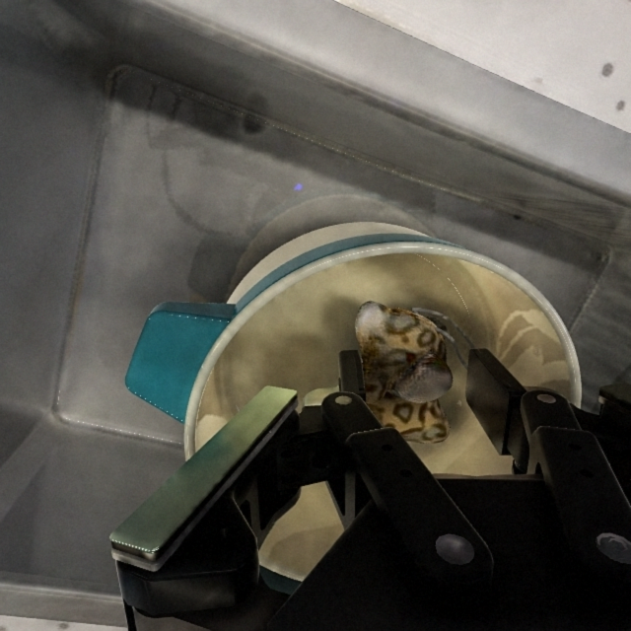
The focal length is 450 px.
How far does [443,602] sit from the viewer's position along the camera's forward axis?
0.068m

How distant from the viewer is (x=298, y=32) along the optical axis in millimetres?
93

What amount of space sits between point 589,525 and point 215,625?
6.3cm

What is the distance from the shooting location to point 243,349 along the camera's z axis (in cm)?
18.4

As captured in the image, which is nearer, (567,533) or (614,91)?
(567,533)

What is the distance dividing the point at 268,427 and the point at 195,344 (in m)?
0.033

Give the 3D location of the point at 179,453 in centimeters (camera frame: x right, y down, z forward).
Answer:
(-6.0, 6.0, 19.8)

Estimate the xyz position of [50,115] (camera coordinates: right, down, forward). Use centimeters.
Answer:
(-7.3, -5.5, 12.4)

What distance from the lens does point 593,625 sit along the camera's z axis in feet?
0.212

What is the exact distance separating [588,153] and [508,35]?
0.034 metres

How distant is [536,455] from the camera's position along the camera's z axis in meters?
0.102

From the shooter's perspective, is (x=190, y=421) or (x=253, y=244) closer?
(x=190, y=421)

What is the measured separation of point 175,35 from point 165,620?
0.115 m

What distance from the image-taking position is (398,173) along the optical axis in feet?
0.562

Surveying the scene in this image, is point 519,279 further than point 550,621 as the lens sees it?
Yes

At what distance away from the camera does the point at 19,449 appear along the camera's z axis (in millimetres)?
166

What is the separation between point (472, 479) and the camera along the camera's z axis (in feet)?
0.316

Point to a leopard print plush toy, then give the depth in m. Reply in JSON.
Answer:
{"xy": [398, 367], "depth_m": 0.164}
